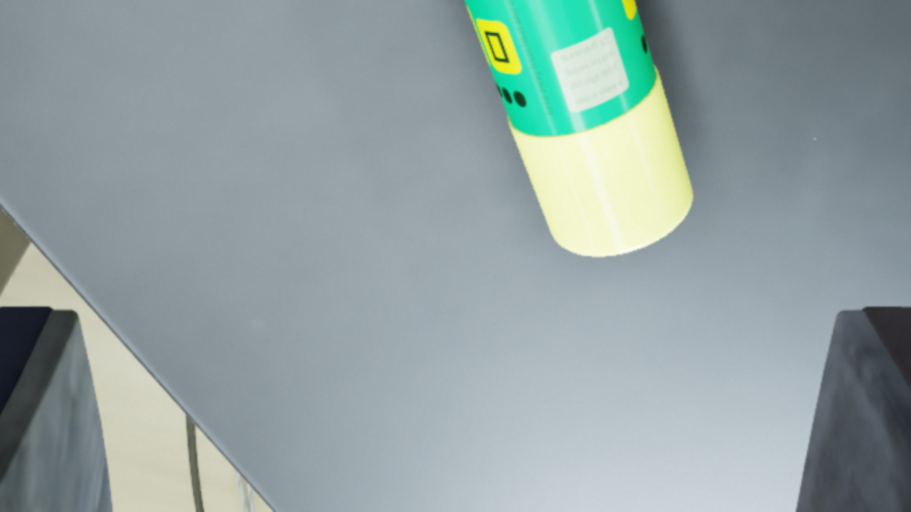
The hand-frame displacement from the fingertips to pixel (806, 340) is 0.087 metres to the right, 0.105 metres down and 0.150 metres forward.
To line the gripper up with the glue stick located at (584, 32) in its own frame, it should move 0.024 metres to the right and 0.013 metres down.
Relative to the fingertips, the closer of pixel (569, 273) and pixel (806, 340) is pixel (569, 273).
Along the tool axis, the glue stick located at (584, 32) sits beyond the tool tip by 0.116 metres.
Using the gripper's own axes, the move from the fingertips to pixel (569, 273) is 0.028 metres to the right, 0.085 metres down and 0.149 metres forward.
